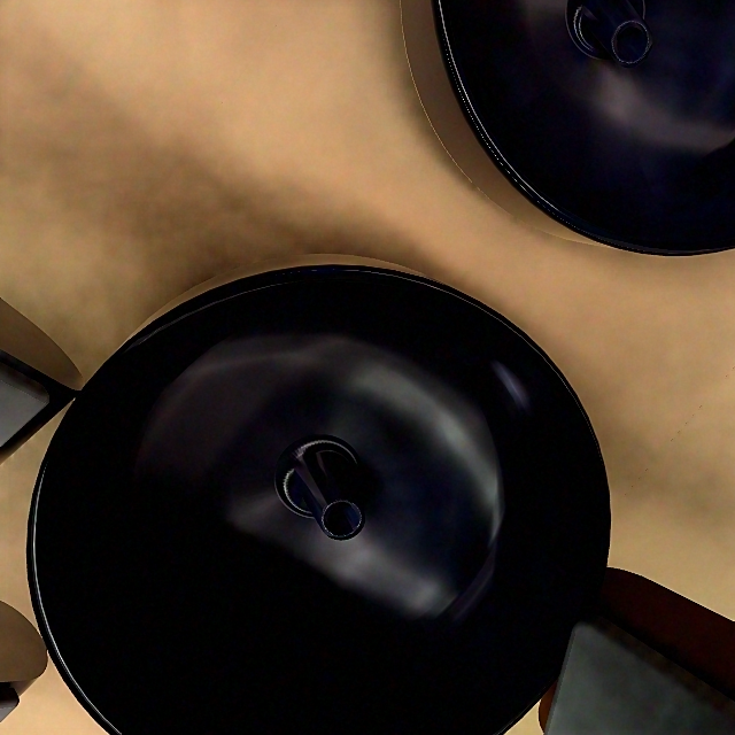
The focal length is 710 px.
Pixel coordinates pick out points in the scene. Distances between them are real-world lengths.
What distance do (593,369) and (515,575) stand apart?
0.047m

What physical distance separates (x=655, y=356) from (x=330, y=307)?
7.4 centimetres

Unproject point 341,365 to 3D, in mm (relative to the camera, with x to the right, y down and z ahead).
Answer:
(-4, 0, 114)

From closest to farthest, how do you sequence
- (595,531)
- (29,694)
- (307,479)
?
(595,531), (307,479), (29,694)

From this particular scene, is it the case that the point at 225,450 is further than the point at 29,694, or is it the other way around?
the point at 29,694

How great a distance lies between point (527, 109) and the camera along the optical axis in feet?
0.391

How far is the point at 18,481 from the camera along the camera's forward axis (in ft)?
0.432

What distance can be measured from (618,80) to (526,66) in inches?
0.68

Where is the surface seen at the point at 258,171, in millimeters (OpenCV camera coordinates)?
(-19, -34, 123)

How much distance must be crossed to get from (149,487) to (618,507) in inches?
3.82

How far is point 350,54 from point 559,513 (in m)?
0.083

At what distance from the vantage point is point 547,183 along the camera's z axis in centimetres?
11.9

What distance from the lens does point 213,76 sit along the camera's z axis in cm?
11.8

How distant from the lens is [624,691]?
3.62 inches

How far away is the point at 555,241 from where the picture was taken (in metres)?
0.134

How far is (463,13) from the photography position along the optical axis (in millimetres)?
112

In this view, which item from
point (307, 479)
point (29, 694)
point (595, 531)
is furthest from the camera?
point (29, 694)

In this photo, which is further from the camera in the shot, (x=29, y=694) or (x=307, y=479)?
(x=29, y=694)

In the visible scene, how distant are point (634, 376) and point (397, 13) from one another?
0.082 meters

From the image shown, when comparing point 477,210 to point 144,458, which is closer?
point 144,458

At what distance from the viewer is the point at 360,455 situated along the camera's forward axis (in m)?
0.120

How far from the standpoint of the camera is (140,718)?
98 mm

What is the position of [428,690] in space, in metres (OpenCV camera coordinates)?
(0.010, 0.052, 0.115)
